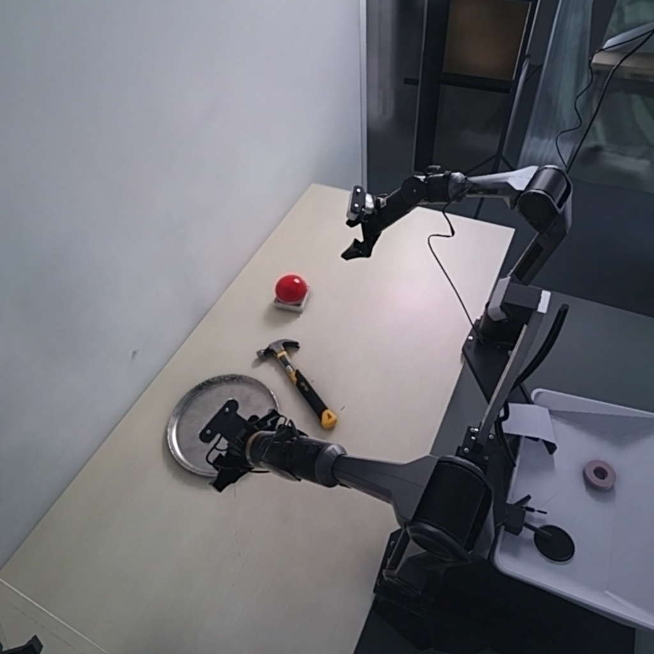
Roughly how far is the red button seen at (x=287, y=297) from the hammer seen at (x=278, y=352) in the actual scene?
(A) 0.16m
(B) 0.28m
A

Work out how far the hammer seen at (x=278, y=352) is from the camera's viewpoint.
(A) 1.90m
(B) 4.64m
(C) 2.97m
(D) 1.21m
D

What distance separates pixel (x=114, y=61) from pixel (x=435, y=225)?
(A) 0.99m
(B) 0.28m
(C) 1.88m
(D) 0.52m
A

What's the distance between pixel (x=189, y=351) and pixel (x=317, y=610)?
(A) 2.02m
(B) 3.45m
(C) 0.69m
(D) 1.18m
C

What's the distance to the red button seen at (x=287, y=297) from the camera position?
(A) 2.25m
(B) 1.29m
B

